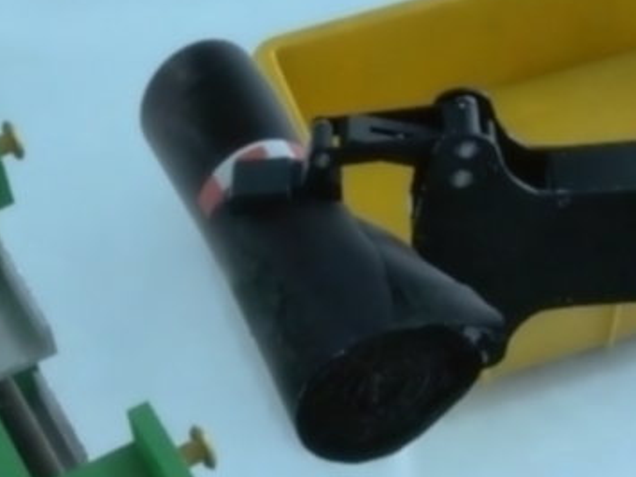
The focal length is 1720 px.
Prompt: how far is it the black garbage bag roll located at (377, 307) to point (239, 113)
[inches]
Response: about 4.2 inches

Prompt: What's the distance between point (445, 235) and point (262, 298) (inches)?
Response: about 2.3 inches

Prompt: Find the distance between the black garbage bag roll located at (377, 307) and the camera. [inches]
Response: about 18.5 inches

Prompt: how far apart point (584, 67) and point (500, 38)
[inches]
Response: about 2.3 inches

Prompt: Nearer to camera: point (500, 38), or point (445, 235)?
Response: point (445, 235)

Prompt: Is point (617, 153) more distant from the camera than 40 inches? Write 1 for yes and 0 for no.
Response: 0

